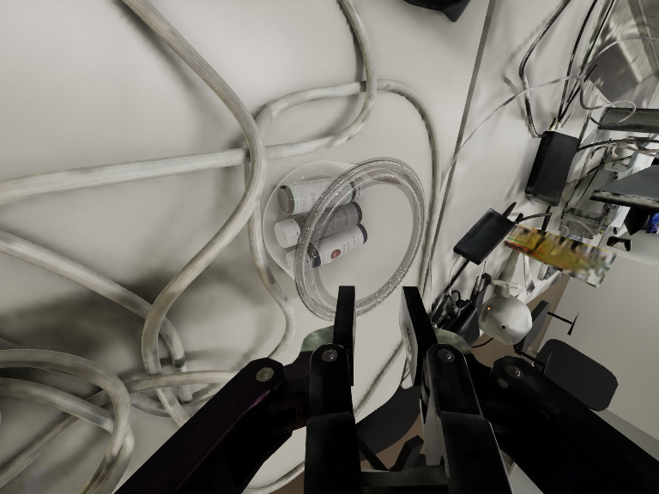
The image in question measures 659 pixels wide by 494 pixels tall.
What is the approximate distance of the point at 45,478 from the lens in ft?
0.699

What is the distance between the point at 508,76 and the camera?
1.186ft

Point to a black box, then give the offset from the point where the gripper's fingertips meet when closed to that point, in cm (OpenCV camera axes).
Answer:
(477, 240), offset (21.8, -3.7, 29.8)

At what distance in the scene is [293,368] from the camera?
9.3cm

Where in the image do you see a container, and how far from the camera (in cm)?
[278, 240], 20.8 cm

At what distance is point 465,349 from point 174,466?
88 mm

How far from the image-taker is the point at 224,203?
0.213 m

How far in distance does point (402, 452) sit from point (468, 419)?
0.897 meters

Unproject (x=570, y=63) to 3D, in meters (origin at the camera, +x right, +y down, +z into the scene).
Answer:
(0.420, -0.318, 0.445)

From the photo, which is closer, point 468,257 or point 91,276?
point 91,276

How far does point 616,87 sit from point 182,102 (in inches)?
39.71

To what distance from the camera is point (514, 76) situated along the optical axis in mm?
370

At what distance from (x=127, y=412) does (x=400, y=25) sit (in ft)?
1.182

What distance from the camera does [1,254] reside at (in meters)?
0.161

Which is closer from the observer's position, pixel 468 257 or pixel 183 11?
pixel 183 11

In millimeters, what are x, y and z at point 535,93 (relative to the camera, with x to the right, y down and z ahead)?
(334, -246, 420)

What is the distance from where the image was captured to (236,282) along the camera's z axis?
24.1 cm

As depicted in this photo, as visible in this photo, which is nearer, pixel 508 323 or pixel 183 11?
pixel 183 11

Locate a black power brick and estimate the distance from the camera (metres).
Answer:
[559,159], 0.501 metres

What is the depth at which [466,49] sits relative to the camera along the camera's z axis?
29.8 cm
